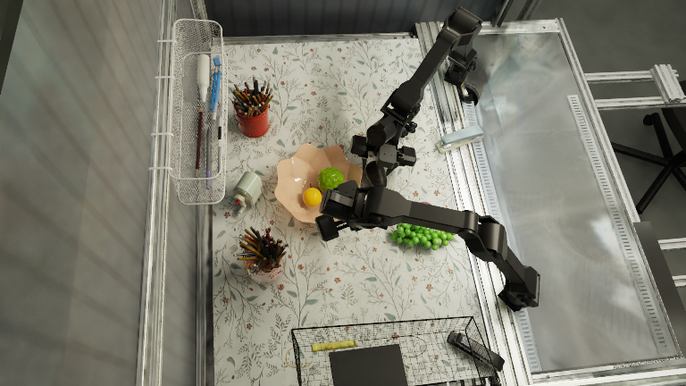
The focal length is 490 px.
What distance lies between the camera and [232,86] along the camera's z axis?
1.556 metres

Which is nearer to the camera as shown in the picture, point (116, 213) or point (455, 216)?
point (116, 213)

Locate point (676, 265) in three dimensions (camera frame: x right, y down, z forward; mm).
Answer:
(1535, 335, 2262)

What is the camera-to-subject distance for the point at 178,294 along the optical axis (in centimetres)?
110.8

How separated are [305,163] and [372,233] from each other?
28.2cm

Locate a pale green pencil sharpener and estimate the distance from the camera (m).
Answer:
(246, 184), 1.321 m

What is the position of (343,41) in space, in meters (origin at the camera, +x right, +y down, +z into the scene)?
(0.002, -0.513, 1.667)

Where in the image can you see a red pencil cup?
[249,125]

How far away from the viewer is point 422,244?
1.356 m

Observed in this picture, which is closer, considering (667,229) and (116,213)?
(116,213)

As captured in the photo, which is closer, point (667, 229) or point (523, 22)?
point (523, 22)

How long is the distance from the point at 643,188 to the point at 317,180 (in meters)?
1.855

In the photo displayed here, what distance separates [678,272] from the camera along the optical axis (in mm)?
2247

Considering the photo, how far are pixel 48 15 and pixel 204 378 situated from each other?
94.4 centimetres

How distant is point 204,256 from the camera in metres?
1.337

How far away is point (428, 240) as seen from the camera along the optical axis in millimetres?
1363

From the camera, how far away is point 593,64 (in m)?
2.727

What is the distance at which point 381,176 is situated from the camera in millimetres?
1406

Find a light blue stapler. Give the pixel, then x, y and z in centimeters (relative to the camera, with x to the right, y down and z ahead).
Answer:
(472,135), at (39.9, -17.7, 151.0)

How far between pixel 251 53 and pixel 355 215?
0.842 meters

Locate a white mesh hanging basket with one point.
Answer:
(222, 53)
